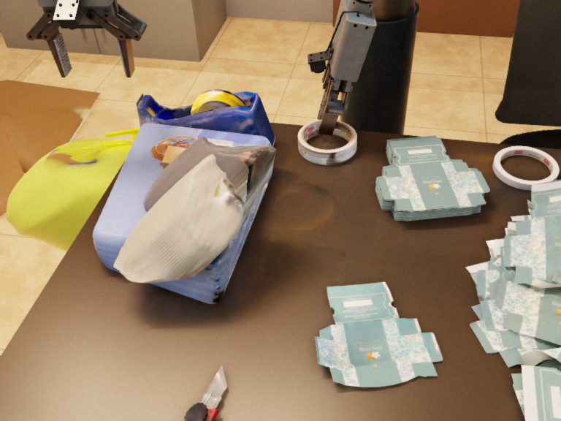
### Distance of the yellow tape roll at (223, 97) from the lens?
0.924 meters

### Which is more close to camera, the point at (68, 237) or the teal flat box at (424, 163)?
the teal flat box at (424, 163)

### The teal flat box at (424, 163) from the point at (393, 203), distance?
0.095 meters

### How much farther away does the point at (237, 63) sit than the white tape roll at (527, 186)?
1.856 meters

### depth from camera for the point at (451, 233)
0.837 meters

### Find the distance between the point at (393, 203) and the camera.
0.857 meters

